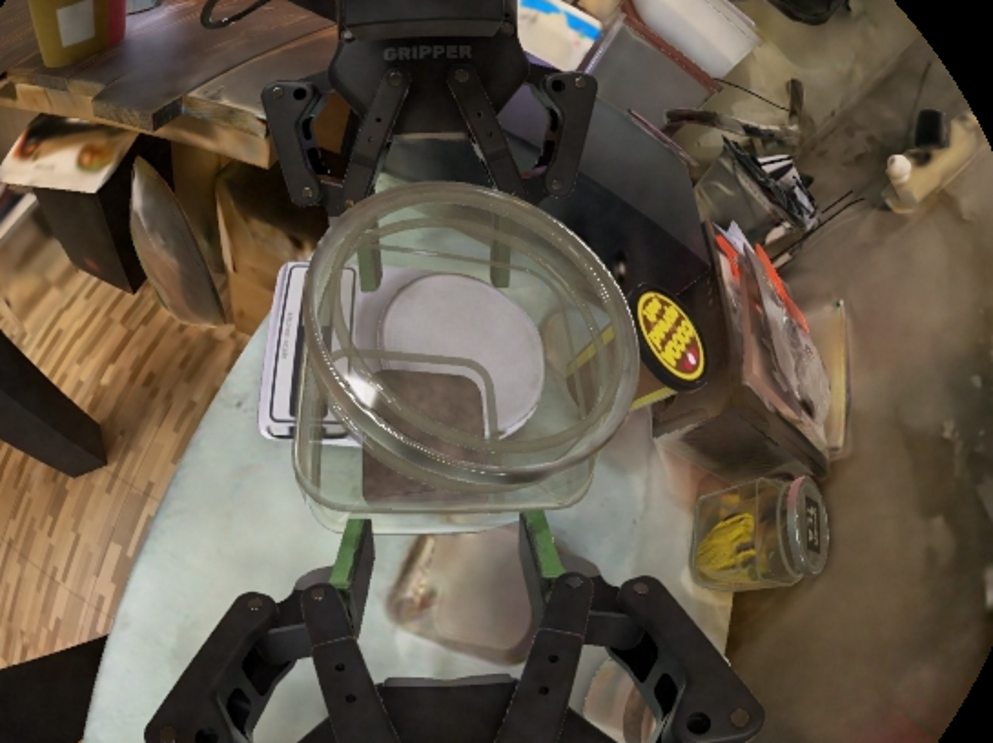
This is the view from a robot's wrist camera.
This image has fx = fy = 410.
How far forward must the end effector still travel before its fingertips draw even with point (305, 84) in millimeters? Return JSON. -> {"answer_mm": 34}
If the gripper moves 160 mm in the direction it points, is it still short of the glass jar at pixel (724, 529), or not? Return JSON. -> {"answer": false}
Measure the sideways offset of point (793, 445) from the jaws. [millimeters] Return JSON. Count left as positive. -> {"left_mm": -328}
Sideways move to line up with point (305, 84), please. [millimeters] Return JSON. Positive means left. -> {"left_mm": 56}
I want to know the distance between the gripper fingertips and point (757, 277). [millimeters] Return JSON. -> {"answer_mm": 377}
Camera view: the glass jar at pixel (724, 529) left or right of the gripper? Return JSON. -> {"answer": "right"}
